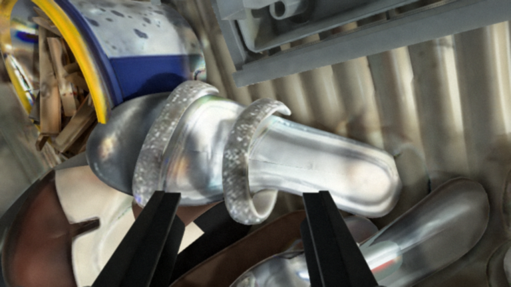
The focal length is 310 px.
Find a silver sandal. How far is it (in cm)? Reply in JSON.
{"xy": [219, 131], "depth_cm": 23.1}
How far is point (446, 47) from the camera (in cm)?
19.8
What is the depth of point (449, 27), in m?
0.142
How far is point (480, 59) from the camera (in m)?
0.191
